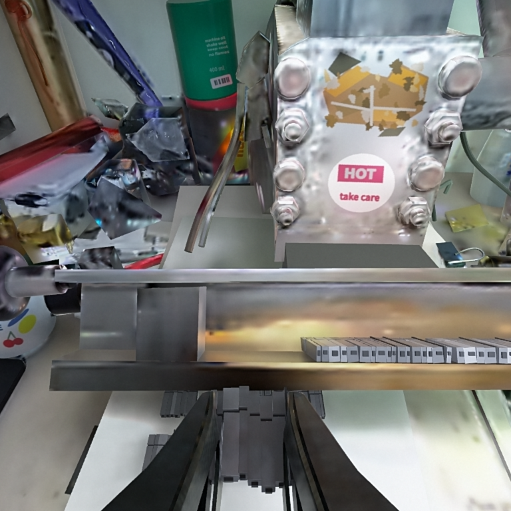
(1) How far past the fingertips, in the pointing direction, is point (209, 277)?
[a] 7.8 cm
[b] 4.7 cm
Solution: [b] 4.7 cm
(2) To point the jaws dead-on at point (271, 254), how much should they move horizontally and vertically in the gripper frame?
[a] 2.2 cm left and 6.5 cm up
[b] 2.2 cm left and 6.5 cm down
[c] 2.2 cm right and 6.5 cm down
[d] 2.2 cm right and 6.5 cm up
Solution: [c] 2.2 cm right and 6.5 cm down
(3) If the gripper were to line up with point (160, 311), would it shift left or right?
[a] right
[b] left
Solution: [b] left
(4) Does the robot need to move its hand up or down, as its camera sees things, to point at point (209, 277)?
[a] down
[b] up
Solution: [b] up
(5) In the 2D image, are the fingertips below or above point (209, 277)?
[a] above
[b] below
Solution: [b] below
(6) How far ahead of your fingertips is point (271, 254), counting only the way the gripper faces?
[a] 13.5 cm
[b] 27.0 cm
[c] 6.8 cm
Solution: [b] 27.0 cm
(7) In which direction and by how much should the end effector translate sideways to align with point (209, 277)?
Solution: 1.5 cm left
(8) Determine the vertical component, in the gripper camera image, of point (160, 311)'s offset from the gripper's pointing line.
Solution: 0.7 cm up
